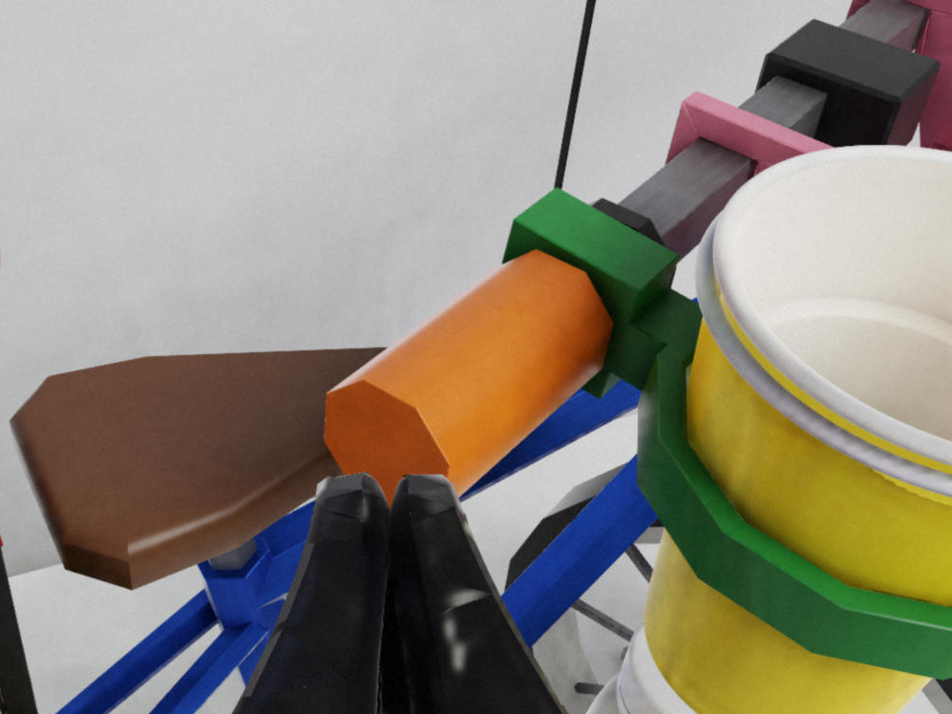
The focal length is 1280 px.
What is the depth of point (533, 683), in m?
0.103
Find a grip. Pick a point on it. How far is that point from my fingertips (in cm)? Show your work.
Where the fingertips would meet: at (383, 540), depth ≈ 13.5 cm
Grip: at (534, 360), depth ≈ 20.5 cm
Ahead = object depth - fingertip depth = 20.5 - 13.5 = 7.0 cm
Right of the fingertips ≈ 2.6 cm
Down from the fingertips ≈ -2.4 cm
Distance = √(ahead² + right² + down²) = √(7.0² + 2.6² + (-2.4)²) = 7.8 cm
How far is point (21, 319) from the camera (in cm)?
48.0
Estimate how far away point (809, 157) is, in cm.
20.3
